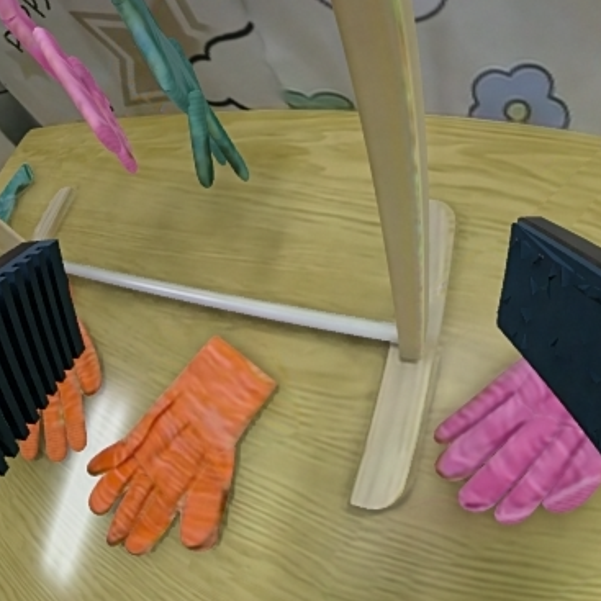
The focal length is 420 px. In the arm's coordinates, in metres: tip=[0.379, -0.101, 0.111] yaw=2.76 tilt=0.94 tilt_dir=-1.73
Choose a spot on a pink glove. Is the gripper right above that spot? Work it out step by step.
Pink glove: at (41, 40)
Spot straight below the gripper: (387, 420)
Gap right in the image: about -0.110 m
Gap up in the image: about 0.146 m
Image right, in the arm's axes = (cos(yaw), sin(yaw)) = (cos(2.76), sin(2.76)) = (-0.928, 0.372)
Image up, in the arm's axes = (-sin(yaw), cos(yaw)) = (-0.372, -0.928)
Move = gap right * image right + gap up * image up = -0.110 * (-0.928, 0.372) + 0.146 * (-0.372, -0.928) = (0.048, -0.176) m
Target = tip + move = (0.379, -0.101) + (0.048, -0.176) = (0.427, -0.277) m
Distance to move = sqrt(0.048^2 + (-0.176)^2) = 0.182 m
Lined up (within 0.02 m)? 0.182 >= 0.02, so no
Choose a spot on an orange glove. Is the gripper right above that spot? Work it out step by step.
Orange glove: at (223, 400)
Spot straight below the gripper: (387, 420)
Gap right in the image: about -0.106 m
Gap up in the image: about 0.024 m
Image right, in the arm's axes = (cos(yaw), sin(yaw)) = (cos(2.76), sin(2.76)) = (-0.928, 0.372)
Image up, in the arm's axes = (-sin(yaw), cos(yaw)) = (-0.372, -0.928)
Move = gap right * image right + gap up * image up = -0.106 * (-0.928, 0.372) + 0.024 * (-0.372, -0.928) = (0.089, -0.062) m
Target = tip + move = (0.379, -0.101) + (0.089, -0.062) = (0.468, -0.163) m
Distance to move = sqrt(0.089^2 + (-0.062)^2) = 0.108 m
Lined up (within 0.02 m)? 0.108 >= 0.02, so no
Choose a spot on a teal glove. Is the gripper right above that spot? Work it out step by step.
Teal glove: at (138, 22)
Spot straight below the gripper: (387, 420)
Gap right in the image: about -0.068 m
Gap up in the image: about 0.159 m
Image right, in the arm's axes = (cos(yaw), sin(yaw)) = (cos(2.76), sin(2.76)) = (-0.928, 0.372)
Image up, in the arm's axes = (-sin(yaw), cos(yaw)) = (-0.372, -0.928)
Move = gap right * image right + gap up * image up = -0.068 * (-0.928, 0.372) + 0.159 * (-0.372, -0.928) = (0.004, -0.173) m
Target = tip + move = (0.379, -0.101) + (0.004, -0.173) = (0.383, -0.274) m
Distance to move = sqrt(0.004^2 + (-0.173)^2) = 0.173 m
Lined up (within 0.02 m)? 0.173 >= 0.02, so no
